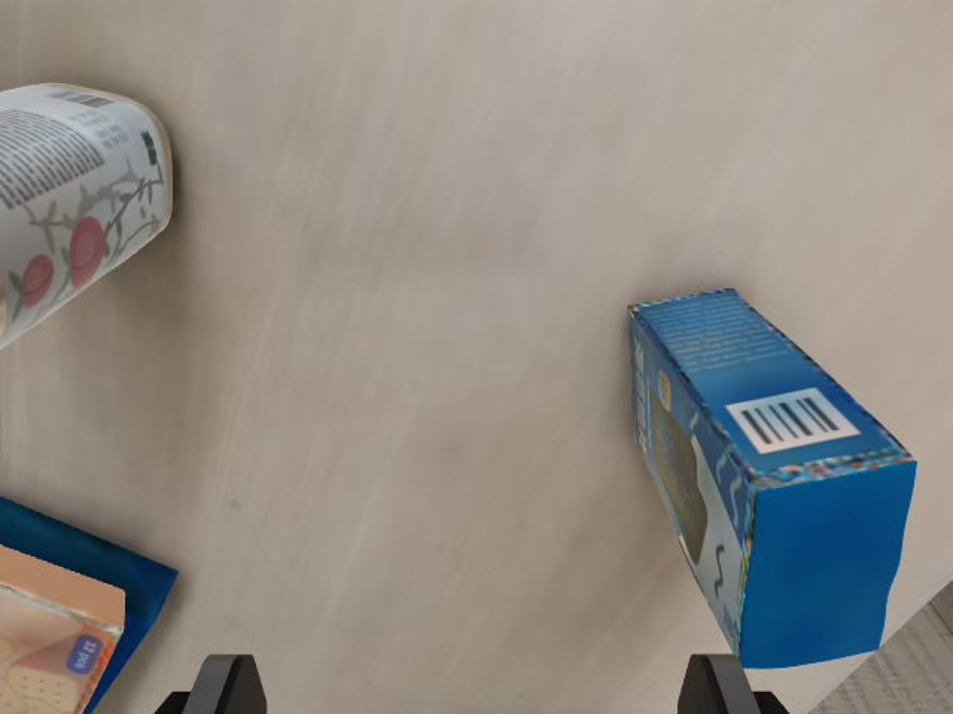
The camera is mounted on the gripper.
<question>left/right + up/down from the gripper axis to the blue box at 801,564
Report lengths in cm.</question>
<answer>Right 10.3 centimetres; down 4.8 centimetres</answer>
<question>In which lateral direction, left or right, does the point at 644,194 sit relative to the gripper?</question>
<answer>Right</answer>
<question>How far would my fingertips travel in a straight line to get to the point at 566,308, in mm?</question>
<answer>208 millimetres</answer>
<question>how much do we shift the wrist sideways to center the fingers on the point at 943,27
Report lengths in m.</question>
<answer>Right 0.182 metres</answer>
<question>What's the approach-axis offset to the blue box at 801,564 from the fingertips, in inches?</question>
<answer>2.6 inches</answer>
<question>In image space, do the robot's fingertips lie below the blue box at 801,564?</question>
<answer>Yes</answer>
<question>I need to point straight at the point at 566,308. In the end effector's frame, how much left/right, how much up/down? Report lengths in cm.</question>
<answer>Right 4.4 centimetres; down 2.6 centimetres</answer>
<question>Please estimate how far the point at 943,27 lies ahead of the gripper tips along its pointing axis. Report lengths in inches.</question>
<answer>8.1 inches</answer>
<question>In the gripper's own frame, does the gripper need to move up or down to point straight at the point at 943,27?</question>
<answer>Up</answer>
